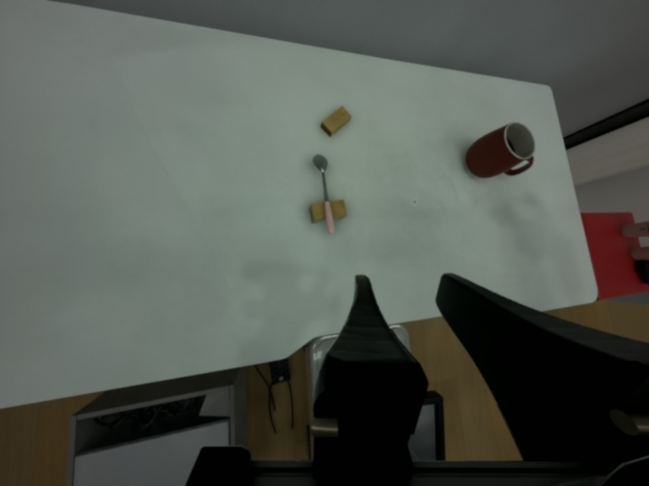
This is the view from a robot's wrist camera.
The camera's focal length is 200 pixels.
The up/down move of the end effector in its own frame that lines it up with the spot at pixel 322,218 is 2.2 centimetres down.
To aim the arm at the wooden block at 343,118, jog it 1.0 centimetres to the left and 14.1 centimetres up.
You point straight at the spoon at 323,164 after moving 4.8 centimetres to the left and 6.2 centimetres up.
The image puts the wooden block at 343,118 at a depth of 38.0 centimetres.
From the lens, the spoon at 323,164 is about 33.7 centimetres away.
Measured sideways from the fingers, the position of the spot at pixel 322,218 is 4.9 centimetres to the left.
